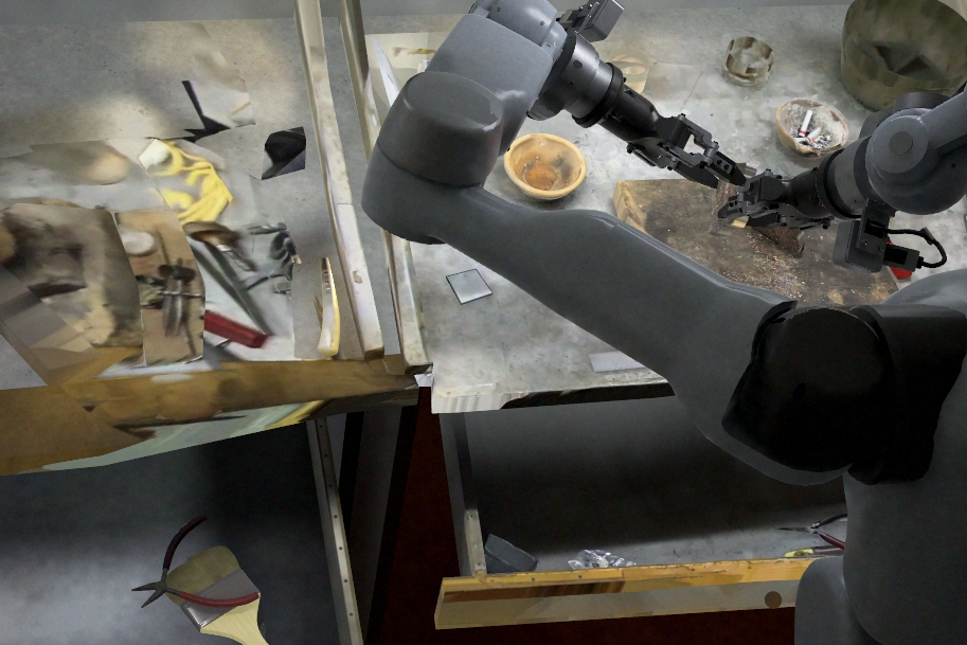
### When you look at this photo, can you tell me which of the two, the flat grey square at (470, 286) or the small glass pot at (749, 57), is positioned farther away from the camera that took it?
The small glass pot is further away.

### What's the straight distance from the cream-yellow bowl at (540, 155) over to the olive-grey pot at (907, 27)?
It's about 1.9 feet.

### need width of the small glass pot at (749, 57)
Probably around 0.2 feet.

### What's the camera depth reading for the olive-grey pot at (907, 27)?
Its depth is about 7.1 feet.

